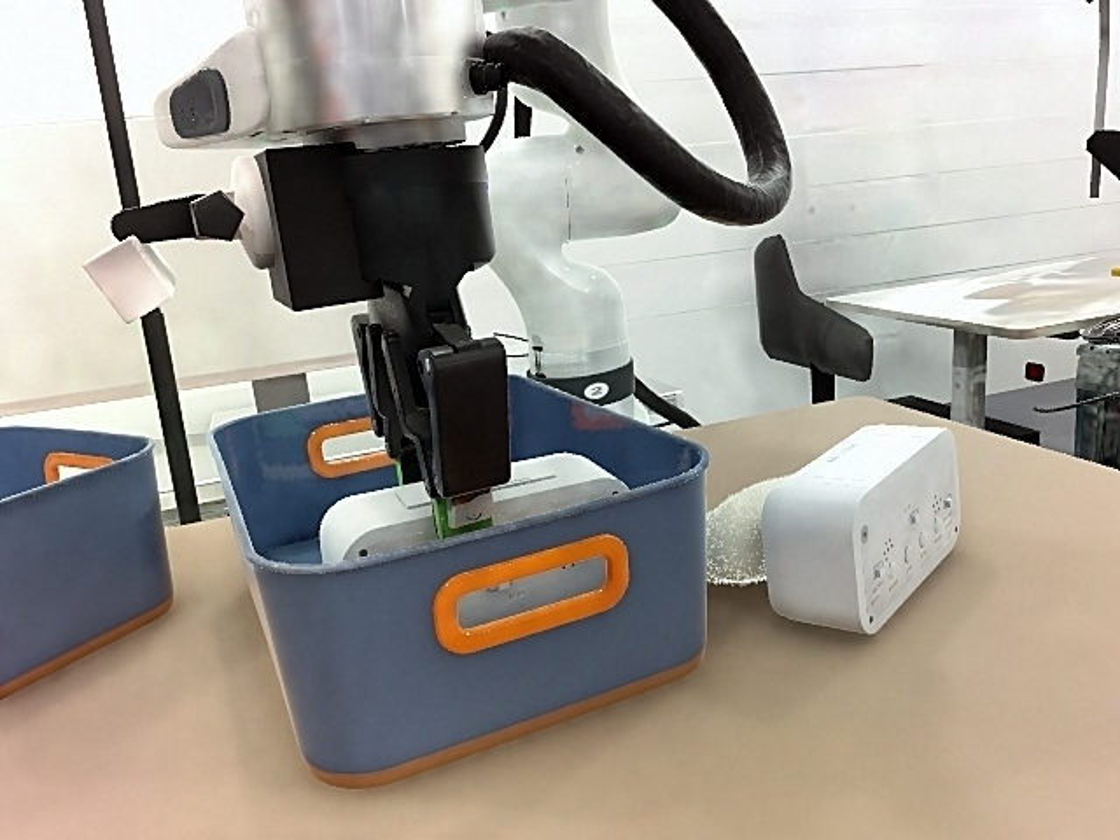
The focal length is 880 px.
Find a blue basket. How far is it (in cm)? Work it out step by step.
Position in the image: (389, 709)
Opposite edges: (259, 616), (704, 490)
Apparent span = √((704 − 259)² + (616 − 490)²) = 462 px
True span ≈ 18.3 cm
Distance = focal length × true span / apparent span = 880 × 18.3 / 462 = 34.9 cm
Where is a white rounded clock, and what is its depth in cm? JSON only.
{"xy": [828, 562], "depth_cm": 40.0}
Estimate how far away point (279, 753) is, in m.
0.369
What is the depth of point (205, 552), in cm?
60.1
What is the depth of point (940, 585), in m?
0.455
